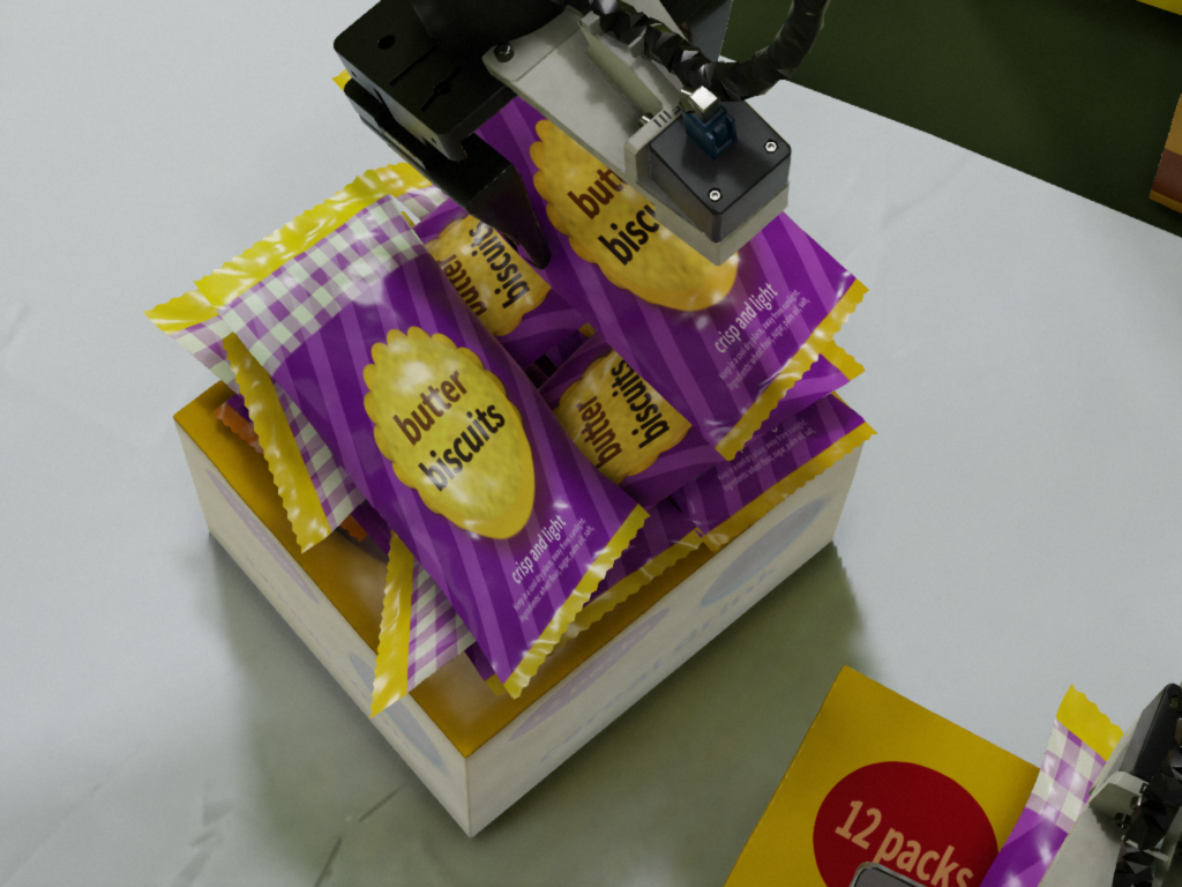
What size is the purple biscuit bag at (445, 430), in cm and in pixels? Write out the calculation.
Actual size: about 17.4 cm
Endpoints: (286, 222), (581, 607)
Size in the image = sqrt((581 - 286)^2 + (607 - 222)^2) = 485 px
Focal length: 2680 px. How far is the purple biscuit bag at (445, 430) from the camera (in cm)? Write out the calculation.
Distance = focal length * actual size / size in the image = 2680 * 17.4 / 485 = 96.1 cm
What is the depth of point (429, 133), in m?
0.787
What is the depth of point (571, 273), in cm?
86.6
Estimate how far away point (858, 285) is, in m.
0.861
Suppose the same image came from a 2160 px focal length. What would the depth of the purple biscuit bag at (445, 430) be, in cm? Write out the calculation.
Distance = focal length * actual size / size in the image = 2160 * 17.4 / 485 = 77.5 cm
